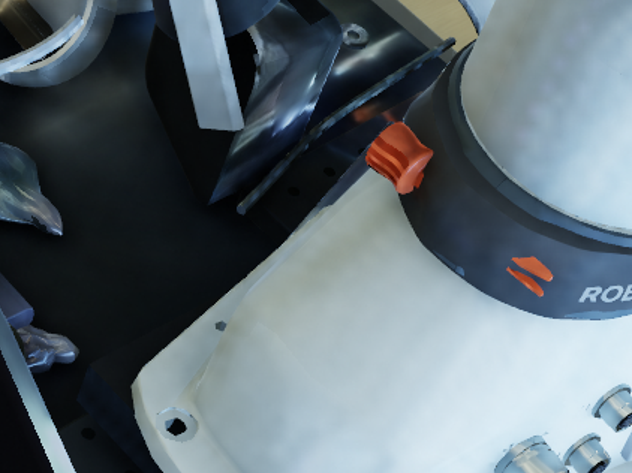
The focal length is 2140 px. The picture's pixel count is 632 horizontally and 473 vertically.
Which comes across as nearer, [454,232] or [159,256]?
[454,232]

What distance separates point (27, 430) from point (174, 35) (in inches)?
20.27

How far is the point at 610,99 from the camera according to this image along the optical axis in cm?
72.0

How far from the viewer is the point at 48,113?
1.00 metres

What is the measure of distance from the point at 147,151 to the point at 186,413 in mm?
216

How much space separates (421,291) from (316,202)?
22.7cm

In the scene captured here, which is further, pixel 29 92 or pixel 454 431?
pixel 29 92

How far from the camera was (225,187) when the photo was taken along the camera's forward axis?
3.204ft

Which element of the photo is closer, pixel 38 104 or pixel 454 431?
pixel 454 431

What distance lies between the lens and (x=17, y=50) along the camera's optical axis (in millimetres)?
1024

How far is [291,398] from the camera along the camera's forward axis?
776mm

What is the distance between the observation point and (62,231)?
941 millimetres

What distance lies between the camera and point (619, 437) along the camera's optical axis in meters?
0.85

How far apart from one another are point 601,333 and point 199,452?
15.6 cm

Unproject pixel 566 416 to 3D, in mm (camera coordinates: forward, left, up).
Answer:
(798, -93, -67)

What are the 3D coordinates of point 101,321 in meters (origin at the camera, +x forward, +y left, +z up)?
(0.922, 0.093, -0.037)

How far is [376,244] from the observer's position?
2.578ft
